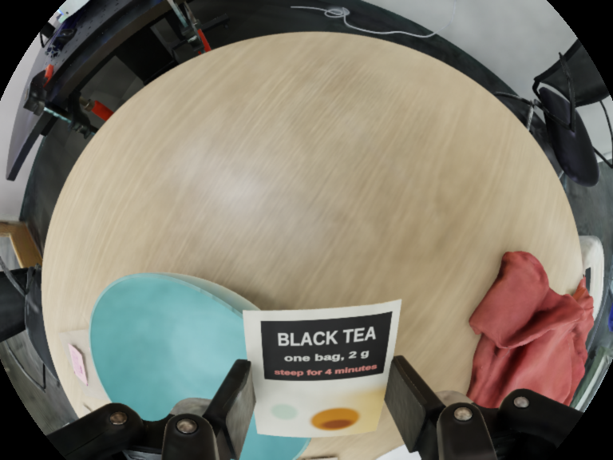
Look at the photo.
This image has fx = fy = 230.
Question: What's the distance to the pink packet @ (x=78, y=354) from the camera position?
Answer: 162 mm.

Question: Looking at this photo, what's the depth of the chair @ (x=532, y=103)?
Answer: 494 mm.

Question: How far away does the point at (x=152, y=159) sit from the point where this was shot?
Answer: 177 mm.

